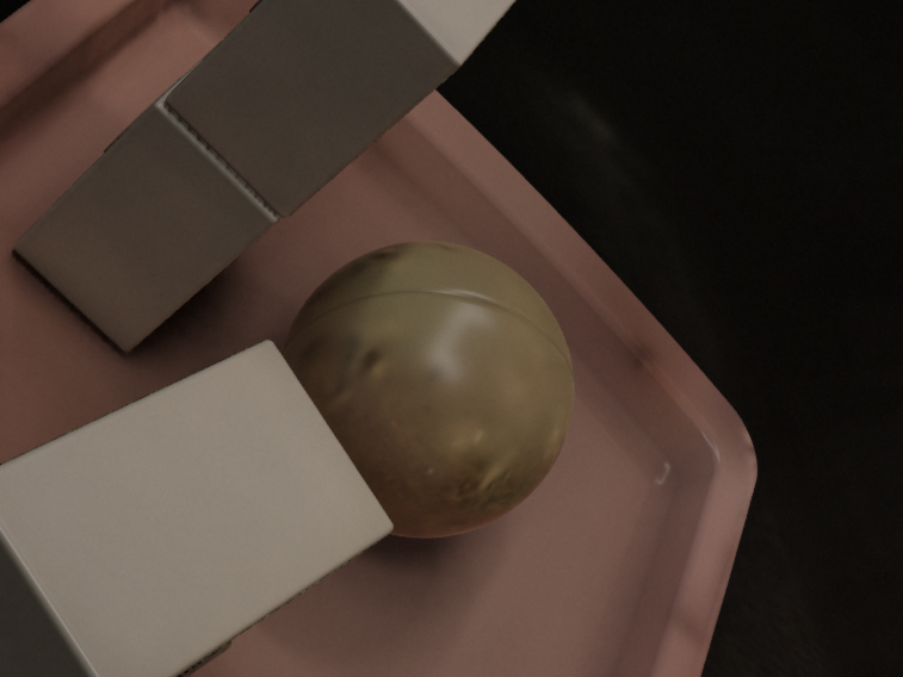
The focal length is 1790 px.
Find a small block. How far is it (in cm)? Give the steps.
Location: (153, 256)
Edge pixels: (115, 139), (234, 258)
Size in the image = sqrt((234 - 115)^2 + (258 - 139)^2) = 168 px
True size: about 2.1 cm
Depth = focal length * true size / size in the image = 1790 * 2.1 / 168 = 22.4 cm
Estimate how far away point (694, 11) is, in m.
0.427
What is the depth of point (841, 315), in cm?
40.8
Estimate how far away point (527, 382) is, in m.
0.240
